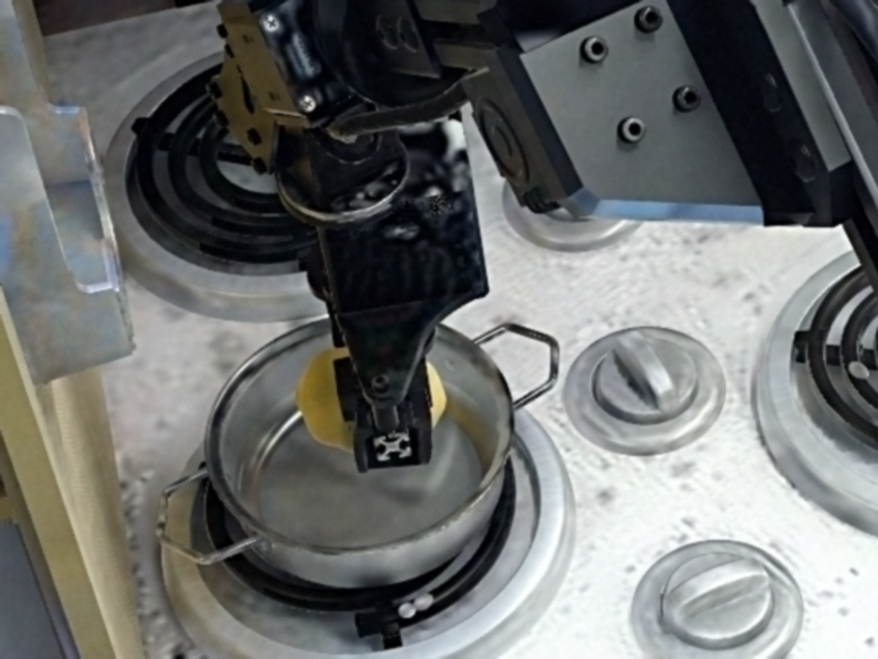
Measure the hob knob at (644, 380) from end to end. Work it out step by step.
Actual size ~ 3.5 cm
Opposite edges: (599, 367), (696, 395)
Size in the image = sqrt((696 - 599)**2 + (395 - 367)**2) = 101 px
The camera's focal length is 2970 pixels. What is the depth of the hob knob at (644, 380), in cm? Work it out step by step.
Distance = focal length * actual size / size in the image = 2970 * 3.5 / 101 = 102.9 cm
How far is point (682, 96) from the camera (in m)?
0.542
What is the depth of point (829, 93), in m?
0.533
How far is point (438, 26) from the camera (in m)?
0.705
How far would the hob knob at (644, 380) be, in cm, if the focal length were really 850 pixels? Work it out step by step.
Distance = focal length * actual size / size in the image = 850 * 3.5 / 101 = 29.5 cm
